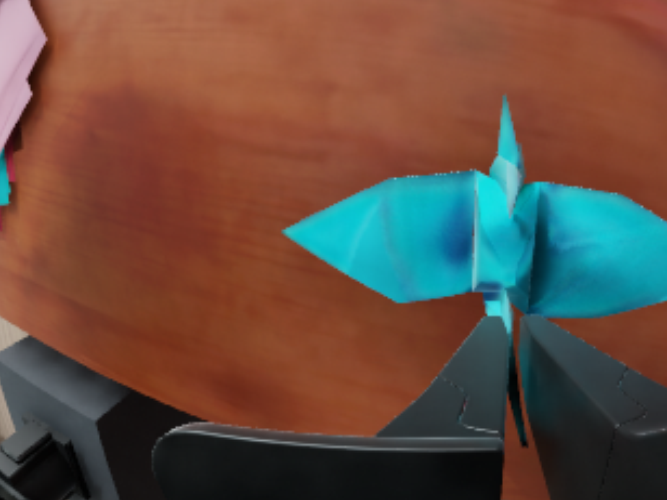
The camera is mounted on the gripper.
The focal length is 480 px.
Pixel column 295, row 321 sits 8 in from the camera.
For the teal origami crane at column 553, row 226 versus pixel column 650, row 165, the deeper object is pixel column 650, row 165.
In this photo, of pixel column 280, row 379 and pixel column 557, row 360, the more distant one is pixel column 280, row 379.
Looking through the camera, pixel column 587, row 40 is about 5 in away.
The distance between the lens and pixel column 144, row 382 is 10 in.
